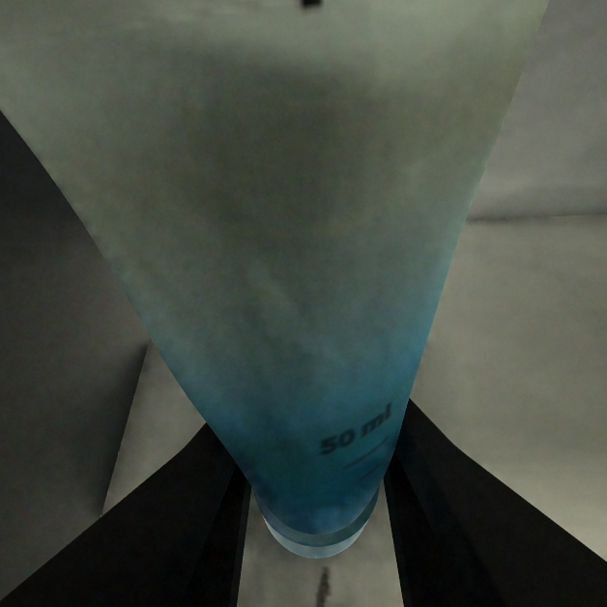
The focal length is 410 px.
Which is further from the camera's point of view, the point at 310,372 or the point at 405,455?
the point at 405,455

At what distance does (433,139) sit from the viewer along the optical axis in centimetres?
4.3

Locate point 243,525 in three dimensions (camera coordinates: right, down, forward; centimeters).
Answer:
(-1.4, 5.0, 9.4)

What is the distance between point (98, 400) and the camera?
0.161m

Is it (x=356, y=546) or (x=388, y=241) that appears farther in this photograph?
(x=356, y=546)

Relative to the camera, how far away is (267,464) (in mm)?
67

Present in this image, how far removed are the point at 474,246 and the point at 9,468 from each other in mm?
255

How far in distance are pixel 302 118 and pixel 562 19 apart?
0.777ft

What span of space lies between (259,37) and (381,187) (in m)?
0.018

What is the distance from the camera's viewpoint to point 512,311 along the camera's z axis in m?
0.223

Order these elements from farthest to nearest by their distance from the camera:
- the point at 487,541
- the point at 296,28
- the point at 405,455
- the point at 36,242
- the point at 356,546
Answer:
the point at 356,546, the point at 36,242, the point at 405,455, the point at 487,541, the point at 296,28

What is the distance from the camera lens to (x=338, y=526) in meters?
0.094

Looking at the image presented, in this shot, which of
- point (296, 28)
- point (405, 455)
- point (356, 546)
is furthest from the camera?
point (356, 546)

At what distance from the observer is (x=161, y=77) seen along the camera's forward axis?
30 millimetres

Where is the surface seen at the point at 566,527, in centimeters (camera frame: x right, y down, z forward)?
(9.7, 8.2, 15.2)

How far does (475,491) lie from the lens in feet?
0.201

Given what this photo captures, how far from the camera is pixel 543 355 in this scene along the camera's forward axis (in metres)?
0.203

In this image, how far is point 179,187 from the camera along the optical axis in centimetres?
3.4

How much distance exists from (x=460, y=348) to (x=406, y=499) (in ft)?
0.428

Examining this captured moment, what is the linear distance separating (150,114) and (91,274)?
0.482 ft

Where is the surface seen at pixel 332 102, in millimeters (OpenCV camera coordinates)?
(3, -18, 36)

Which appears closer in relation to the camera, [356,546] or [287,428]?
[287,428]

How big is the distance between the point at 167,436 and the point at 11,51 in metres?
0.176
